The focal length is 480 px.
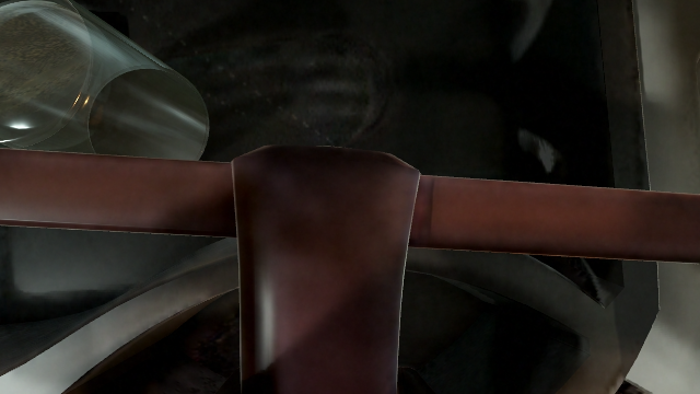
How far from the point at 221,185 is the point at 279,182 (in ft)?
0.046

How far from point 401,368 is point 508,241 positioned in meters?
0.031

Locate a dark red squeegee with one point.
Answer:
(342, 212)

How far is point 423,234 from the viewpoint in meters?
0.088

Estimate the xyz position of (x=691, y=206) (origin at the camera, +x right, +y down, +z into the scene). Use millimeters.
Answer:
(65, 2, 91)

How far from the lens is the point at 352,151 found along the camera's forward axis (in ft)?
0.260

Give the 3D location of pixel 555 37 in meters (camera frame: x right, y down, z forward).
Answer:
(0.088, -0.068, 0.204)

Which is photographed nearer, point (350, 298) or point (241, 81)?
point (350, 298)

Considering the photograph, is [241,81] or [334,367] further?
[241,81]

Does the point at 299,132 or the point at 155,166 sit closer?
the point at 155,166

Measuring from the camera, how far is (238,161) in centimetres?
7.9

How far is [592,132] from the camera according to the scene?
0.609 ft

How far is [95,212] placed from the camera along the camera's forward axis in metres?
0.083

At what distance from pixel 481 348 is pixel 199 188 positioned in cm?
18.4

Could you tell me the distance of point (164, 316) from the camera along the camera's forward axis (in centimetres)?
16.8

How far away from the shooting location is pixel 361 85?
249 millimetres

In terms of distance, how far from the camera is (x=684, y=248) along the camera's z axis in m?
0.091

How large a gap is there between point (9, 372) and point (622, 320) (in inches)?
8.65
